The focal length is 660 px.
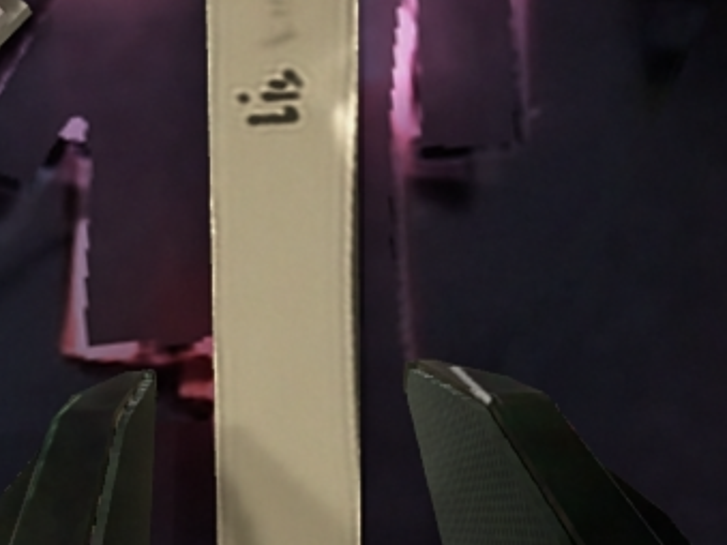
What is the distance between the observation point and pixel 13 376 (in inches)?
4.53

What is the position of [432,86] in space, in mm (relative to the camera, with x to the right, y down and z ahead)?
(12, -36, 139)

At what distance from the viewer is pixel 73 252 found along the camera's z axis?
0.395 ft

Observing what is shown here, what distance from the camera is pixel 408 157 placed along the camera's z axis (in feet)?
0.446

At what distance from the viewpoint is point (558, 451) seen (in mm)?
69

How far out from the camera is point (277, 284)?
124mm

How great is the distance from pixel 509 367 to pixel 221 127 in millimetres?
73

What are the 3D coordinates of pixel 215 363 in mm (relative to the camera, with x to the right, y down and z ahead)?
(-29, 17, 120)

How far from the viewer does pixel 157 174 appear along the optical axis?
0.126m

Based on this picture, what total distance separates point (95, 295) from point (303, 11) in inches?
2.66

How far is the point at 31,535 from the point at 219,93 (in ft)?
0.310

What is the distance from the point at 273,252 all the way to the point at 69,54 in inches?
2.20

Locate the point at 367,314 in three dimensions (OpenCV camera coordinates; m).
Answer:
(0.000, 0.009, 0.130)

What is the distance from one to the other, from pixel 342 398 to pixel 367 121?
0.054m

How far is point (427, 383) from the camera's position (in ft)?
0.313

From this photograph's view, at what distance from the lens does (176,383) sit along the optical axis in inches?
4.77

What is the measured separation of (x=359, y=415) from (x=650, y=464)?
5.9cm

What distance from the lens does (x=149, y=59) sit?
0.128 meters
